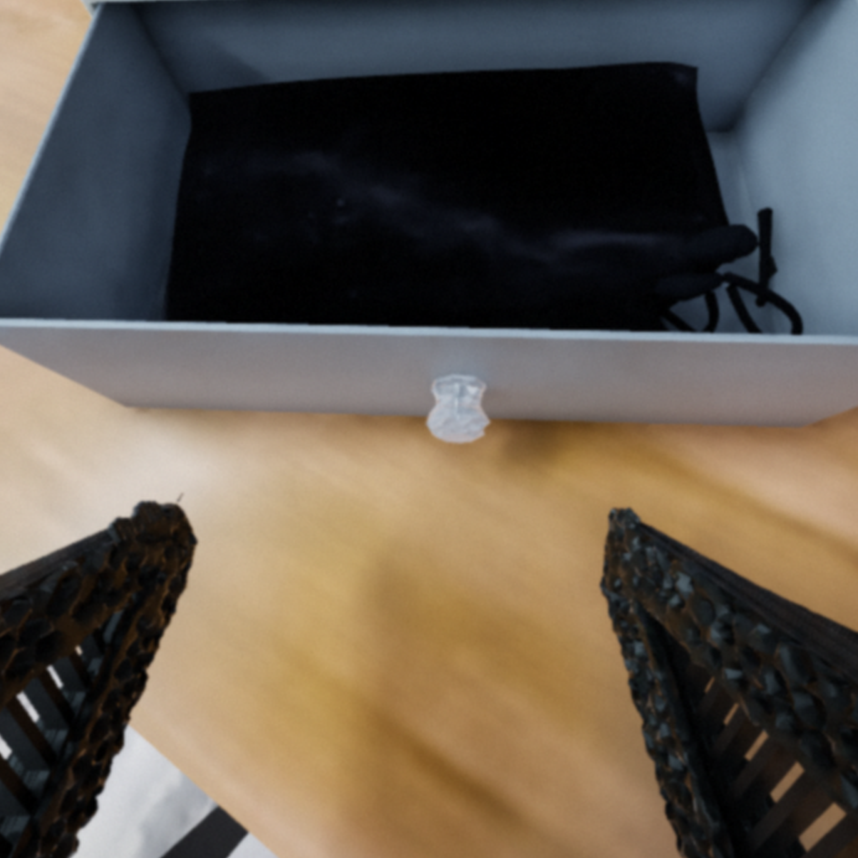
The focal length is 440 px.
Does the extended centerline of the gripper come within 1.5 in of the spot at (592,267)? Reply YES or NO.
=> NO
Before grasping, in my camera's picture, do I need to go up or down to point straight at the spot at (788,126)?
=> up
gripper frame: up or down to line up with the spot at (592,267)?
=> up
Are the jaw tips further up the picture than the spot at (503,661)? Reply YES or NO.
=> YES
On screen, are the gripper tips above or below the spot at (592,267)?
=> below
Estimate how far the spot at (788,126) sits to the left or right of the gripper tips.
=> right: 5.3 in
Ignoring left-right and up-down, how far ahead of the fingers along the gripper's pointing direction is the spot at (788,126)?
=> roughly 4.4 in
